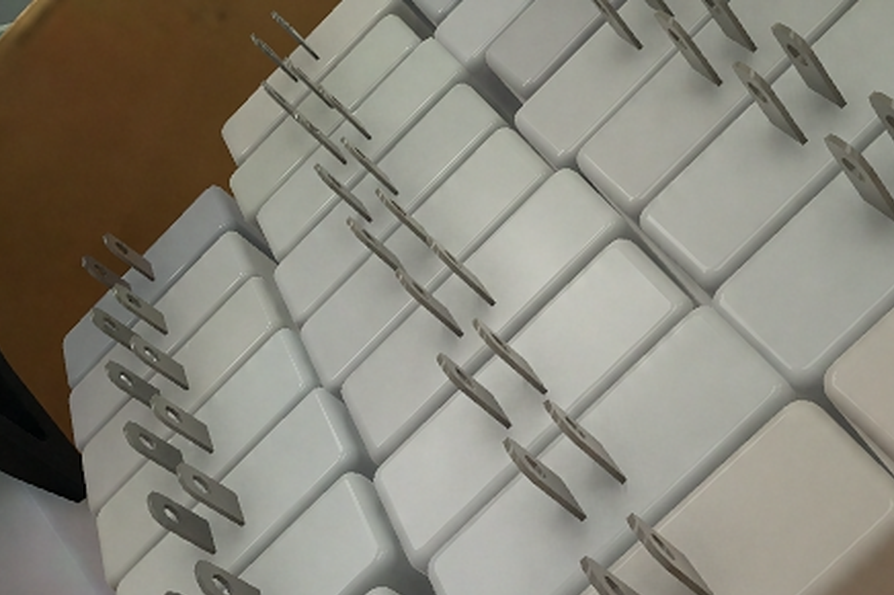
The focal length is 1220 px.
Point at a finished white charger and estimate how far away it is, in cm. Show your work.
Pixel: (489, 413)
Edge pixels: (385, 512), (643, 254)
Size in the image = √((643 - 385)² + (512 - 254)²) = 365 px
Physical size ≈ 5.1 cm
Depth = focal length · physical size / size in the image = 1220 · 5.1 / 365 = 17.0 cm
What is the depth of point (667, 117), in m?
0.18
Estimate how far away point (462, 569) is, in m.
0.16
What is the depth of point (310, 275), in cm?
22.2
